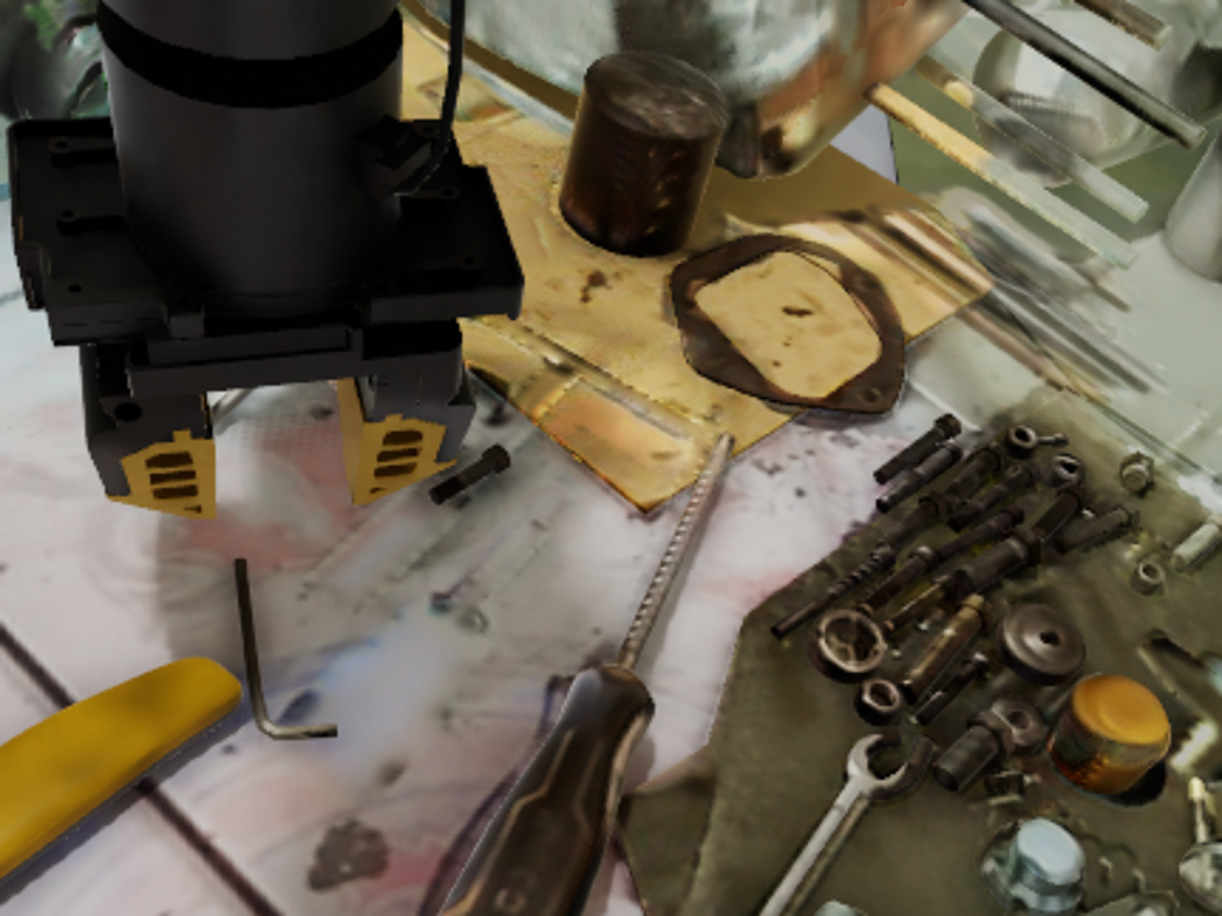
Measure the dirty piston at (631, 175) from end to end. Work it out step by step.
Actual span: about 7.2 cm
Opposite edges: (608, 252), (668, 56)
Span in the image = sqrt((668 - 608)^2 + (252 - 56)^2) = 205 px
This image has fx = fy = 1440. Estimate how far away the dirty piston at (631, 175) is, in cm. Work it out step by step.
Distance = focal length * actual span / span in the image = 1440 * 7.2 / 205 = 50.6 cm
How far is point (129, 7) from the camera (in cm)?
25.0
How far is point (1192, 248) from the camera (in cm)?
61.4
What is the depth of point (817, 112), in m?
0.530
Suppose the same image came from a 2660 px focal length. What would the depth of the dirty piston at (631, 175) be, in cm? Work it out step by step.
Distance = focal length * actual span / span in the image = 2660 * 7.2 / 205 = 93.4 cm
